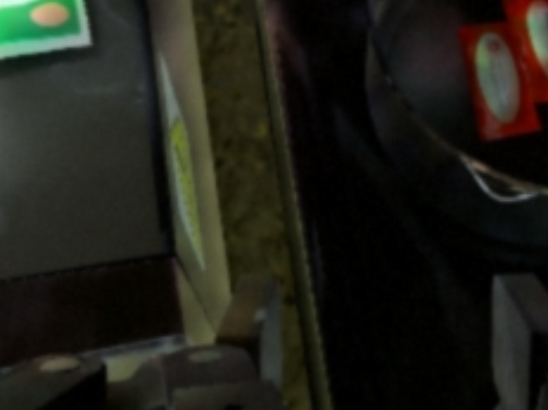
For this image, determine the depth of the sachet @ 499,117. Tell me briefly.
Approximately 50.8 centimetres.
Which is nearer in depth, the spot at 53,276 or the spot at 269,5? Tell me briefly.
The spot at 53,276 is closest.
Compute the depth of the spot at 515,223 in camera coordinates. Tell me briefly.
Depth: 45.3 centimetres.
Need the closer of the spot at 79,84 and the spot at 335,107 to the camera. Tell me briefly.
Going with the spot at 79,84.
10 centimetres: is the spot at 162,292 farther than that from the camera?
Yep
Where along the depth axis is the spot at 409,174, counting from the camera? Tell me briefly.
Somewhere near 48.3 centimetres.
Based on this photo, what's the distance between the sachet @ 499,117 and the spot at 53,276? Tell me briefly.
Around 31.4 centimetres, point to point.
